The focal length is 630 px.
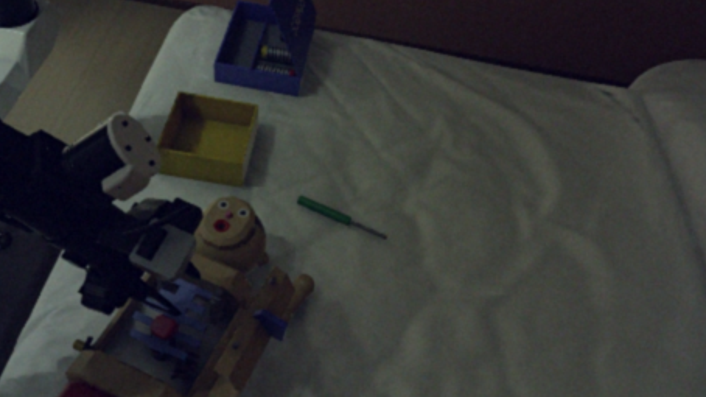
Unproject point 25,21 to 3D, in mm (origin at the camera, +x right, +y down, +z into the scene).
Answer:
(-541, -293, 1022)

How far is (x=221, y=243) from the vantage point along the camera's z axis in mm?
770

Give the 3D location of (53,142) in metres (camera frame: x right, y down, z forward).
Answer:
(-0.242, -0.045, 0.503)

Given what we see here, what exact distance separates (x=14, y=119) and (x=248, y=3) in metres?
0.93

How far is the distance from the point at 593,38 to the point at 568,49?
8.3 cm

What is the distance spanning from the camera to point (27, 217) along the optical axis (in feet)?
1.66

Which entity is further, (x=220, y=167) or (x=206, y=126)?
(x=206, y=126)

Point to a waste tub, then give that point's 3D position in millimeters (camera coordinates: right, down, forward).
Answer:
(212, 125), at (-230, -119, 1018)

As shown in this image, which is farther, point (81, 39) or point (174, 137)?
point (81, 39)

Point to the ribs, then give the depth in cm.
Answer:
(162, 326), 71.8 cm

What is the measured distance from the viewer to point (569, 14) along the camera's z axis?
2007 millimetres

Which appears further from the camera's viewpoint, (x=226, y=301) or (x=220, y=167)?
(x=220, y=167)

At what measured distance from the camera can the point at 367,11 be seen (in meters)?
2.07

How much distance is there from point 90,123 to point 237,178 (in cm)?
101.0

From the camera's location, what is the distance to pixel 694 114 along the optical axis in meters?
1.14

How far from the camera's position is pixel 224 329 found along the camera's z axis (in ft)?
2.56

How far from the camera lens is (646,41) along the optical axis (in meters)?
2.05

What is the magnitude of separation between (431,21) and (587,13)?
19.32 inches

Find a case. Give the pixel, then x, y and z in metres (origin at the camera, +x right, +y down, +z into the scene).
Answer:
(262,24), at (-0.176, -0.337, 1.203)

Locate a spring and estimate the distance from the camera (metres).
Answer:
(272, 52), 1.127 metres

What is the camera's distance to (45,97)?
1.79 metres
